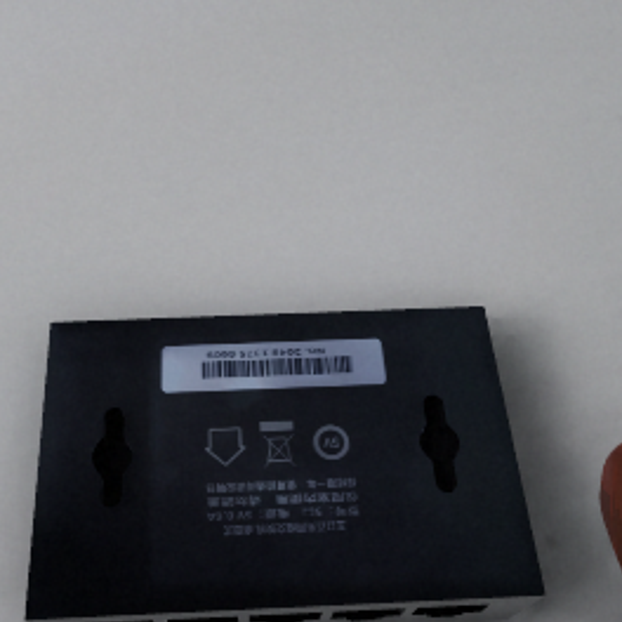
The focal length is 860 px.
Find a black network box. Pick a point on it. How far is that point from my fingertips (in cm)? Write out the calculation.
Where the fingertips would meet: pixel (271, 513), depth ≈ 12.1 cm
Black network box: pixel (220, 448), depth ≈ 14.9 cm
Ahead = object depth − fingertip depth = 14.9 − 12.1 = 2.8 cm
Right of the fingertips ≈ -0.8 cm
Down from the fingertips ≈ -0.3 cm
Total distance = √(ahead² + right² + down²) = √(2.8² + (-0.8)² + (-0.3)²) = 2.9 cm
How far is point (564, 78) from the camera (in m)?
0.226
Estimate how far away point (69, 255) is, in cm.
19.6
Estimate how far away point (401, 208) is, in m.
0.204
